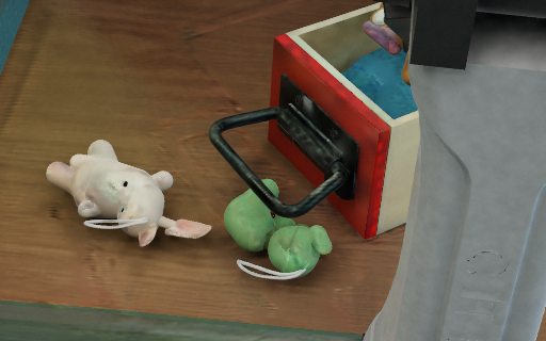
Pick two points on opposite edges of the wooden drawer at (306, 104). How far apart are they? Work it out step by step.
Physical span ≈ 12.4 cm
Edges: (283, 34), (344, 218)
Span in pixels = √((344 - 283)² + (218 - 34)²) = 194 px
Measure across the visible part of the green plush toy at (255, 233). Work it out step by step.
Physical span ≈ 6.6 cm
Edges: (223, 217), (315, 265)
Span in pixels = √((315 - 223)² + (265 - 217)²) = 104 px
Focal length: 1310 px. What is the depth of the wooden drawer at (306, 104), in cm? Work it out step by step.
Depth = focal length · physical span / span in pixels = 1310 · 12.4 / 194 = 83.7 cm
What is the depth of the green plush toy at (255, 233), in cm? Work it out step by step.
Depth = focal length · physical span / span in pixels = 1310 · 6.6 / 104 = 83.1 cm
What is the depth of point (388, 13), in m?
0.741
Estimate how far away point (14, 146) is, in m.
0.875
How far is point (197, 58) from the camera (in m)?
0.963
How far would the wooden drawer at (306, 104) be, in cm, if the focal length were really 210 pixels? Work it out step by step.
Depth = focal length · physical span / span in pixels = 210 · 12.4 / 194 = 13.4 cm
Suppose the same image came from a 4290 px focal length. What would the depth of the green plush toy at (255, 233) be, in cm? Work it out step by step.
Depth = focal length · physical span / span in pixels = 4290 · 6.6 / 104 = 272.2 cm
